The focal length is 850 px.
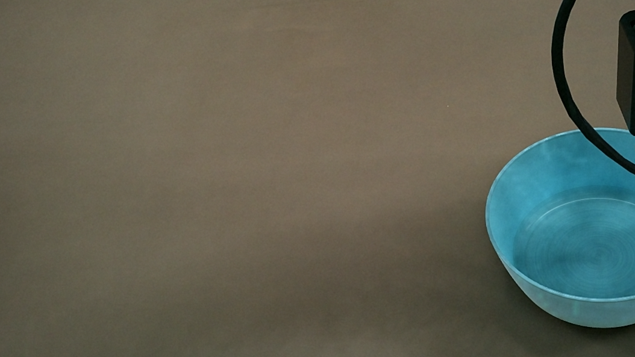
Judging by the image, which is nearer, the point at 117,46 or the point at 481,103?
the point at 481,103

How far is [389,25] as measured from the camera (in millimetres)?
676

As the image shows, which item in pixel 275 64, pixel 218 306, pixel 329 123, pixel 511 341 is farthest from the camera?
pixel 275 64

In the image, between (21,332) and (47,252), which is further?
(47,252)

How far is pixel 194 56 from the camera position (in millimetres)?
713

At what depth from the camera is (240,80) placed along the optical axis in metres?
0.677

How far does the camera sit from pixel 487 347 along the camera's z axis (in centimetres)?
47.0

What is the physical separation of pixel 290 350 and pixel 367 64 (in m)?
0.247

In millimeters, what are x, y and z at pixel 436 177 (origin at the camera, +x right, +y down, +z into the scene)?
(78, -1, 560)

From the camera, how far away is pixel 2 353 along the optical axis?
1.822 ft

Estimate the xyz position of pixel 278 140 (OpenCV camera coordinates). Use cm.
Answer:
(-2.9, -2.8, 62.1)

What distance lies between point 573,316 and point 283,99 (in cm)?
29.3

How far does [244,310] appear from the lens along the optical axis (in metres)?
0.528

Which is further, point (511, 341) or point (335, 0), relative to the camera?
point (335, 0)

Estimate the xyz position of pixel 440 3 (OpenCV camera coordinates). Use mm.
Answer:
(99, -140, 679)

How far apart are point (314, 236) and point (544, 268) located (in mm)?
148

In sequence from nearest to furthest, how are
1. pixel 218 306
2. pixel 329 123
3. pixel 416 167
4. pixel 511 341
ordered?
pixel 511 341 → pixel 218 306 → pixel 416 167 → pixel 329 123

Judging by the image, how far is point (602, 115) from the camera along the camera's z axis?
1.832ft

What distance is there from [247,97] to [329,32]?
3.48 inches

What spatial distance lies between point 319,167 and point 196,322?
0.453 feet

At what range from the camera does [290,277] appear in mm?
536

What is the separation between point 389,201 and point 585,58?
17.9cm

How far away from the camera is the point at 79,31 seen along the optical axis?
782mm
